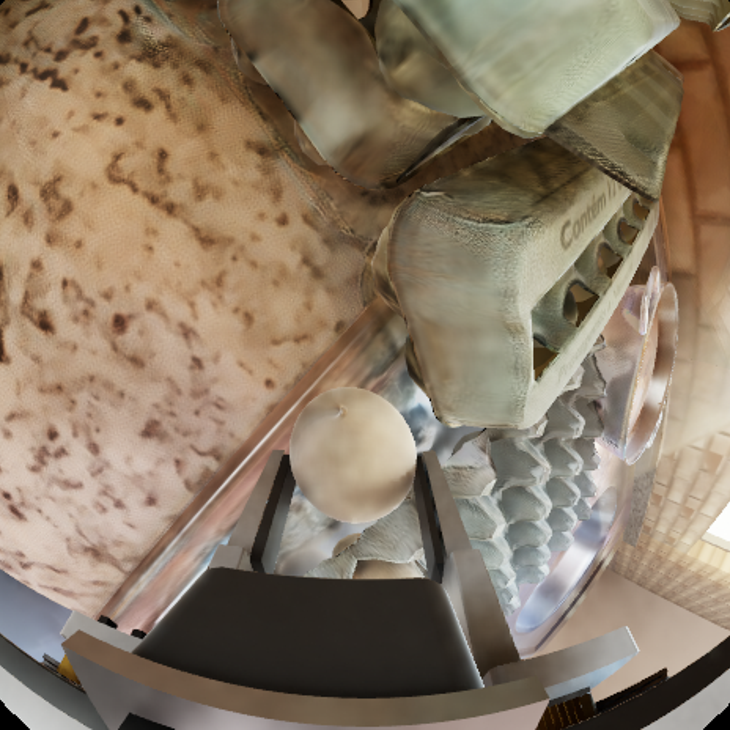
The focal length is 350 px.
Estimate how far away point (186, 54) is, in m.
0.096
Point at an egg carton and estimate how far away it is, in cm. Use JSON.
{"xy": [524, 291], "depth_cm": 9.3}
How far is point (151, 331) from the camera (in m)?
0.120
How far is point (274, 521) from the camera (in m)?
0.083
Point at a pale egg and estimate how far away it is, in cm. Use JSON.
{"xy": [343, 469], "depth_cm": 8.8}
